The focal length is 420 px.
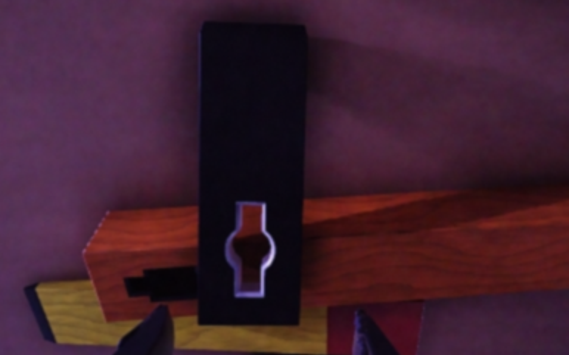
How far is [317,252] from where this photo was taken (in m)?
0.12

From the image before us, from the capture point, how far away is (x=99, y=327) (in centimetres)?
15.0

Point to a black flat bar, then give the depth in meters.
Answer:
[238, 103], 0.103 meters

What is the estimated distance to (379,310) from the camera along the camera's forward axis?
134mm

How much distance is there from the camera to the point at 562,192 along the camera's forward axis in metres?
0.13

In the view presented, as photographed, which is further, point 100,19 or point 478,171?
point 478,171

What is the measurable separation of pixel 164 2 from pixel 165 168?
0.05 meters

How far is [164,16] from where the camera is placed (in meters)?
0.11

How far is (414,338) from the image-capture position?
13.9 centimetres

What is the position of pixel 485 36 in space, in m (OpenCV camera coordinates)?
(0.054, -0.038, 0.110)

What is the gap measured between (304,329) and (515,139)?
3.52 inches

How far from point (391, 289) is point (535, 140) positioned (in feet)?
0.21

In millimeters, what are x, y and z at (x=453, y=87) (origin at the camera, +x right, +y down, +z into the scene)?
(48, -25, 117)

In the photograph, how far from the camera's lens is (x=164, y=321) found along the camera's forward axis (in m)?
0.10

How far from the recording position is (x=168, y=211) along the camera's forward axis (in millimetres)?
131

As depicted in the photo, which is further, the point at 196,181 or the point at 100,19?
the point at 196,181

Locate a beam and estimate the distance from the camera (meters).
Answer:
[531,251], 0.120 meters

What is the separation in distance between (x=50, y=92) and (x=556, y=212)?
144 mm
